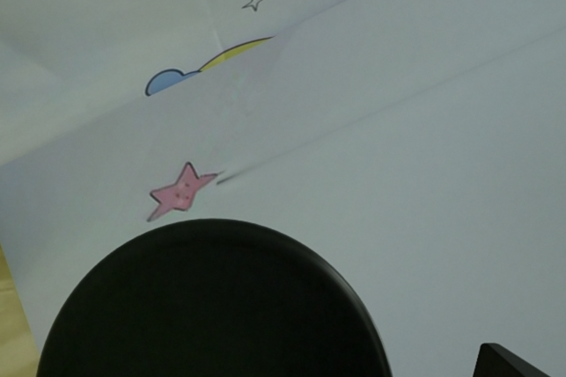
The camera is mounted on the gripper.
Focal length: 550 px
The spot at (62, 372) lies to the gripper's left.
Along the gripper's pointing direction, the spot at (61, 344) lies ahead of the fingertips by 0.01 m.
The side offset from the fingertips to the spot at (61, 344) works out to 0.04 m to the left.
